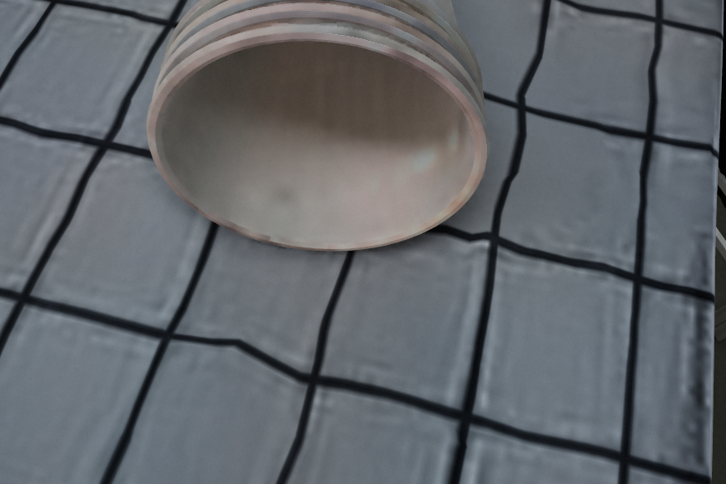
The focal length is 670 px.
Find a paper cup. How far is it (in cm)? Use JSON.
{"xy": [251, 123], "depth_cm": 17.9}
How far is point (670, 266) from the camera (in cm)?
18.0
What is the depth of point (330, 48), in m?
0.204
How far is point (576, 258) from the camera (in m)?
0.181
